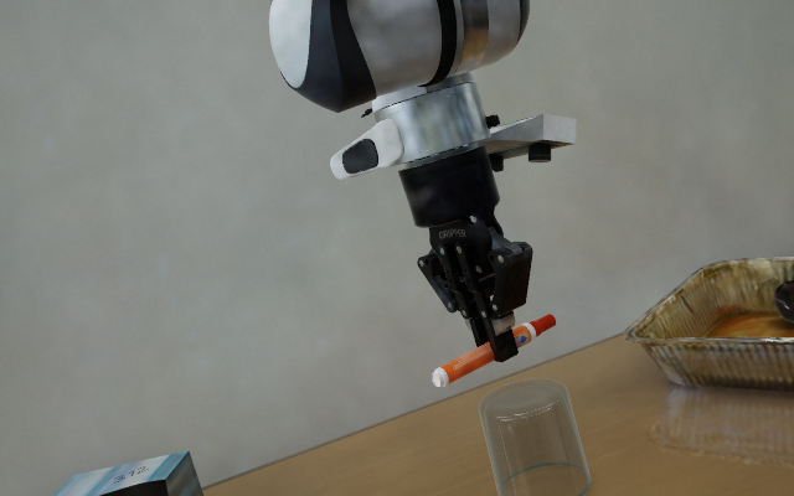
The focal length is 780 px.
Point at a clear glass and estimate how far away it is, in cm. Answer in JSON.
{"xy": [529, 459], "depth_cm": 64.4}
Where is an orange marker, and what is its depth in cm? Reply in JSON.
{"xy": [473, 362], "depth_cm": 64.7}
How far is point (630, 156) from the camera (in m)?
1.05
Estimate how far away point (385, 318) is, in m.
0.96
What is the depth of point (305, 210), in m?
0.92
